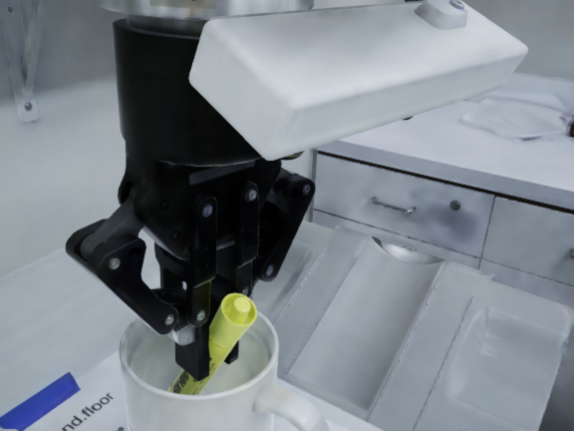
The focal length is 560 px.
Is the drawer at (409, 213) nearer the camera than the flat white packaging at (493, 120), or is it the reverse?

The drawer

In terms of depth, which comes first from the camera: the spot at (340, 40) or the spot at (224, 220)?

The spot at (340, 40)

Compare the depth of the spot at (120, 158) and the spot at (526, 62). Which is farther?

The spot at (526, 62)

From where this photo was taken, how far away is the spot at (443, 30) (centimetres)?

19.7 cm

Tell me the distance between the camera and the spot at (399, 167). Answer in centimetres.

135.3 cm

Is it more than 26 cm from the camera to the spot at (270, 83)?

No

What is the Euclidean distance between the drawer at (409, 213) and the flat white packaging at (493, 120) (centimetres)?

42.3 cm

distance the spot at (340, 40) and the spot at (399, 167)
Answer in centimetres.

122.1 cm

